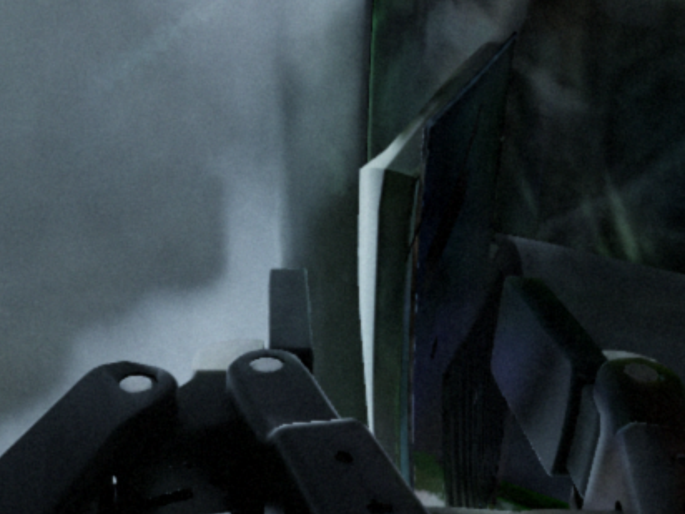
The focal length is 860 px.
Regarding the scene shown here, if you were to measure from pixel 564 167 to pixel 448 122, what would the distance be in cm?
5.3

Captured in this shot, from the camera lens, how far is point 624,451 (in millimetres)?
106

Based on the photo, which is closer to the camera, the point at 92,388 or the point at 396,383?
the point at 92,388

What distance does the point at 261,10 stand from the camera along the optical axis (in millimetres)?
178

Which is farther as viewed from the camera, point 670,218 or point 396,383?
point 670,218

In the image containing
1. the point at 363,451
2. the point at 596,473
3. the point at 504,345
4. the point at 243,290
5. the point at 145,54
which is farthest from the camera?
the point at 243,290

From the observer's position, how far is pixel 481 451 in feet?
0.944

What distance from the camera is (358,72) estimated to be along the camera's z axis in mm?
229

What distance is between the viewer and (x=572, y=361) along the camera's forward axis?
0.137m

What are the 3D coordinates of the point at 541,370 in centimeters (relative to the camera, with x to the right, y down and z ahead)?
(3.4, 1.9, 15.0)

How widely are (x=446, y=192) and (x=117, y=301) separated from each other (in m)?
0.072

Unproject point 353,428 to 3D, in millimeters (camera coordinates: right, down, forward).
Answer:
(1, 20, 102)

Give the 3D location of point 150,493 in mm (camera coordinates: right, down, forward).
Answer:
(-26, 33, 116)

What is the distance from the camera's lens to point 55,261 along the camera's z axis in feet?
0.449

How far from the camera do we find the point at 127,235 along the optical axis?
0.502ft

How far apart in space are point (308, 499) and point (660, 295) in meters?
0.194

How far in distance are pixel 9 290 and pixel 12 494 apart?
0.149 ft

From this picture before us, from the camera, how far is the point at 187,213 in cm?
16.9

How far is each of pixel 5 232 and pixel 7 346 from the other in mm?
19

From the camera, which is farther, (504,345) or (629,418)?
(504,345)

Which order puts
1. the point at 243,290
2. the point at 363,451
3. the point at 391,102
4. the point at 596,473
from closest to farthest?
the point at 363,451, the point at 596,473, the point at 243,290, the point at 391,102

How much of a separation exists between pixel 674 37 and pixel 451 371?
0.093 meters

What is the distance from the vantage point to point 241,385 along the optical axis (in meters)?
0.117
